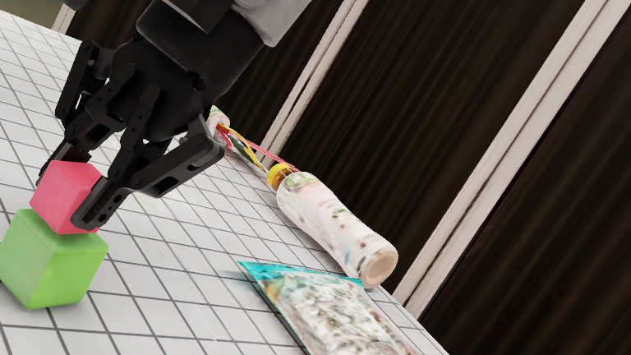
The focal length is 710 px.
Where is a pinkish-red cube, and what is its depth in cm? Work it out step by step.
Location: (66, 192)
Edge pixels: (62, 234), (68, 162)
Apparent size = √((68 − 62)² + (234 − 162)²) = 72 px
True size ≈ 4.9 cm
Depth = focal length × true size / apparent size = 710 × 4.9 / 72 = 48.3 cm
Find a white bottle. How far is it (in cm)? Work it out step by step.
Location: (366, 246)
Edge pixels: (317, 242), (346, 208)
Apparent size = √((346 − 317)² + (242 − 208)²) = 45 px
True size ≈ 5.5 cm
Depth = focal length × true size / apparent size = 710 × 5.5 / 45 = 86.8 cm
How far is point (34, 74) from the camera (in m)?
0.905
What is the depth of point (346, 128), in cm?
148.6
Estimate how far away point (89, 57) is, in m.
0.492
